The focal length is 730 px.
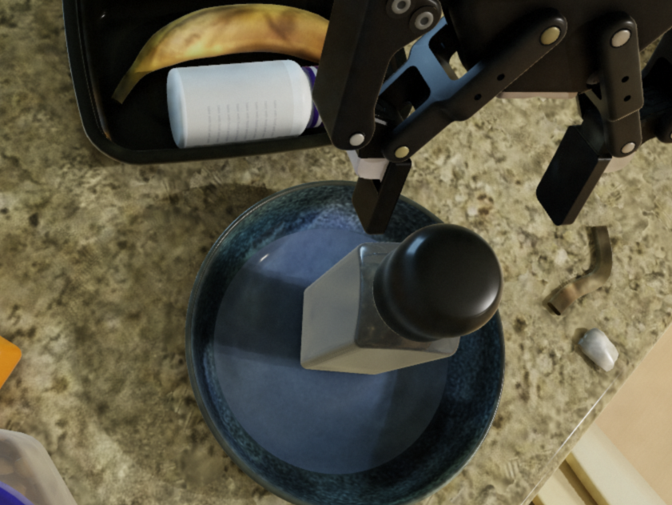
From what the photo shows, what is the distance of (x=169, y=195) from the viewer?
1.531 feet

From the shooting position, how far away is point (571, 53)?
0.24 metres

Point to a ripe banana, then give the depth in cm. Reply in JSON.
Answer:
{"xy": [247, 24], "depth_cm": 48.0}

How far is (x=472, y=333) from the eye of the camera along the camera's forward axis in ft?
1.53

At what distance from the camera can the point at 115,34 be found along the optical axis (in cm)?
48.2

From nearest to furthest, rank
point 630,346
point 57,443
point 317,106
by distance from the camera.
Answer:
point 317,106 → point 57,443 → point 630,346

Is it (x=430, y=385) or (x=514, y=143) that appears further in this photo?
(x=514, y=143)

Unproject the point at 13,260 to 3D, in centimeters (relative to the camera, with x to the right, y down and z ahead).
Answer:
(-19.5, 0.5, 42.6)

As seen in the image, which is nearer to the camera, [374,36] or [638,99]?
[374,36]

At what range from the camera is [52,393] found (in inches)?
16.33

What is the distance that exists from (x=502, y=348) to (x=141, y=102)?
27.9 cm

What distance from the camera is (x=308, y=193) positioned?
0.44 metres

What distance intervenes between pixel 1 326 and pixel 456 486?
300 millimetres

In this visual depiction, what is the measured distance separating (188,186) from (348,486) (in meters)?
0.21

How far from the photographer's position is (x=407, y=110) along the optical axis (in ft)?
1.59

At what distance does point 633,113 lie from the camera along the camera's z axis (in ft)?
0.87

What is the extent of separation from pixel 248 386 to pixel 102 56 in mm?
239

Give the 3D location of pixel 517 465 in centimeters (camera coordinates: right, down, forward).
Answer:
(11.8, 14.0, 49.3)
